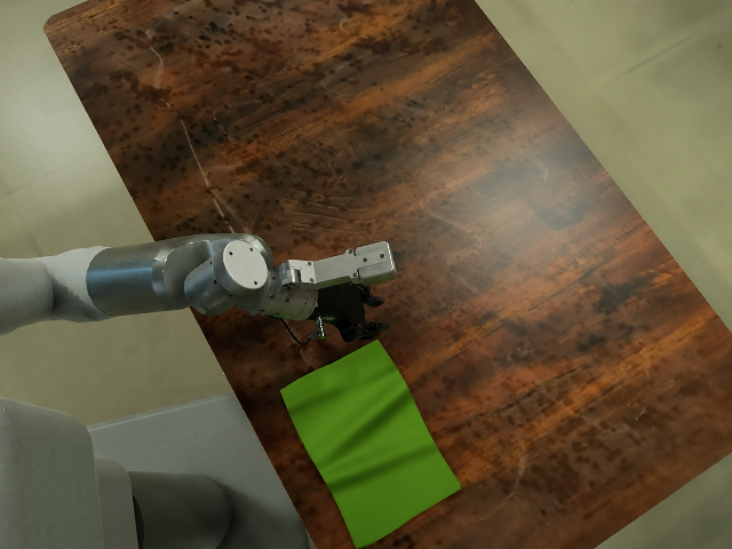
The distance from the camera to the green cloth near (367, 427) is 0.929 m.
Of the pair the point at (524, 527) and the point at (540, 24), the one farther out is the point at (540, 24).
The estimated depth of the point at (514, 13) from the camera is 2.073 m.
